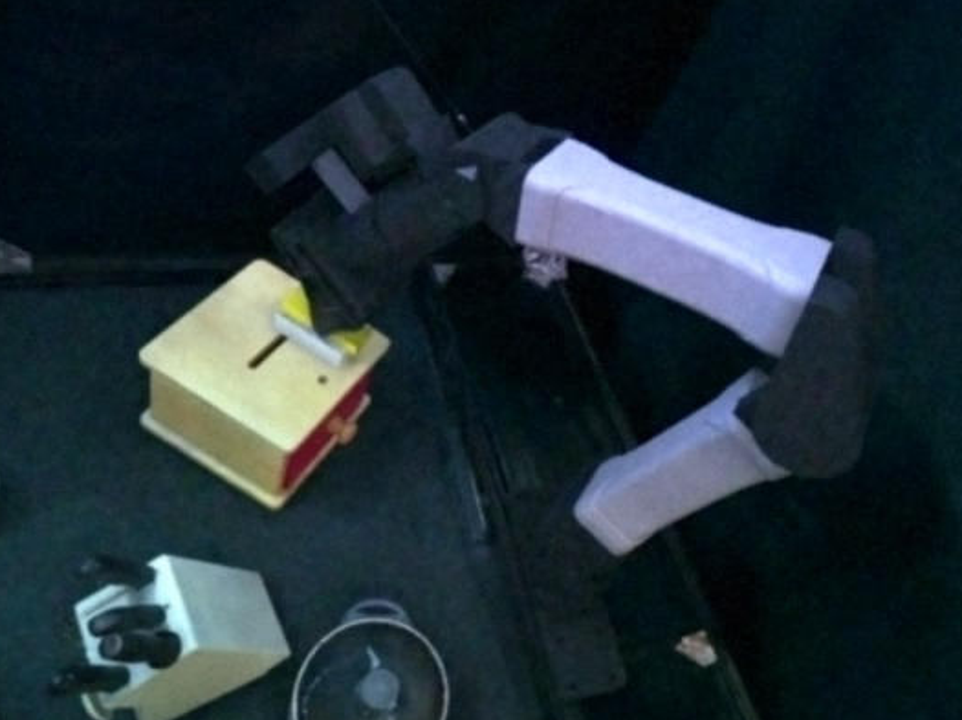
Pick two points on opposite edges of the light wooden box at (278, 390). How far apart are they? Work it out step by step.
Physical size ≈ 17.9 cm
Edge pixels: (174, 324), (351, 437)
Apparent size = √((351 - 174)² + (437 - 324)²) = 210 px
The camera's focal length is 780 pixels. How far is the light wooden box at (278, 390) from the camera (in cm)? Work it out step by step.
Distance = focal length · physical size / apparent size = 780 · 17.9 / 210 = 66.5 cm
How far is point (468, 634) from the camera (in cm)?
69.8
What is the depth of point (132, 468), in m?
0.68
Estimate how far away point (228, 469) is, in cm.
70.1
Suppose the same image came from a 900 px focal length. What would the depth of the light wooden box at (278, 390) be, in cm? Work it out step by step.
Distance = focal length · physical size / apparent size = 900 · 17.9 / 210 = 76.7 cm
